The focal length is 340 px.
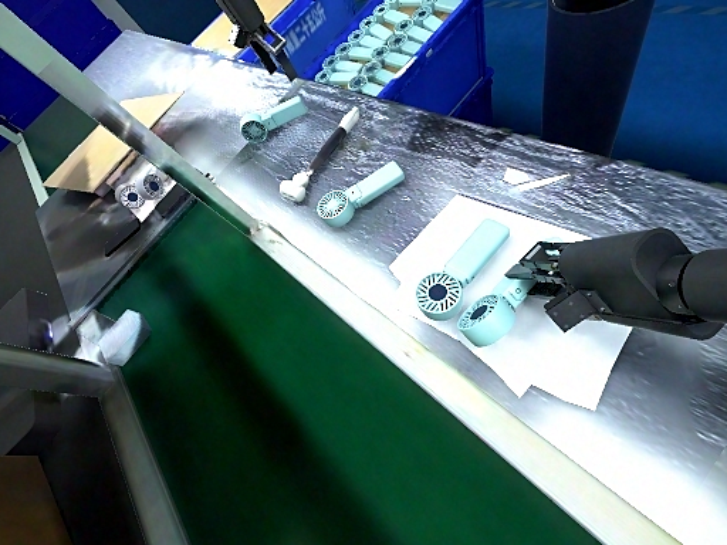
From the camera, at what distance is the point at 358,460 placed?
18.41 inches

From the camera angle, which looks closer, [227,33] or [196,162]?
[196,162]

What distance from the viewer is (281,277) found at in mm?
671

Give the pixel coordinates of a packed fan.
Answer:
[381, 51]

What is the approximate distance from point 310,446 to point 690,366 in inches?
18.86

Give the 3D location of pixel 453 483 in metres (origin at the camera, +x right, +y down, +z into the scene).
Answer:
(0.109, 0.255, 0.414)

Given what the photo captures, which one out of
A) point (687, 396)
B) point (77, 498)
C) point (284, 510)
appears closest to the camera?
point (687, 396)

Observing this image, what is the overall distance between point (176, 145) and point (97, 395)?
0.767m

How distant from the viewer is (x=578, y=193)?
50.7 centimetres

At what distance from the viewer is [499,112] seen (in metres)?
1.611

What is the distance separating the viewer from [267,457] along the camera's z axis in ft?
1.707

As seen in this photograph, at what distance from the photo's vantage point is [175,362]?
2.240 feet

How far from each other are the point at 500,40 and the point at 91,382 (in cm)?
225.0

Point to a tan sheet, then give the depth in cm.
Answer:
[100, 156], 108.2 cm

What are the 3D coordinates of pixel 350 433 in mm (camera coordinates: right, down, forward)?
(-19, 230, 488)

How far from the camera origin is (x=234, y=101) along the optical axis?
106.8 cm

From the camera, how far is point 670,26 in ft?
4.763

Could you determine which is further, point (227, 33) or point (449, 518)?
point (227, 33)

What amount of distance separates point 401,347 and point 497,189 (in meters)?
0.303
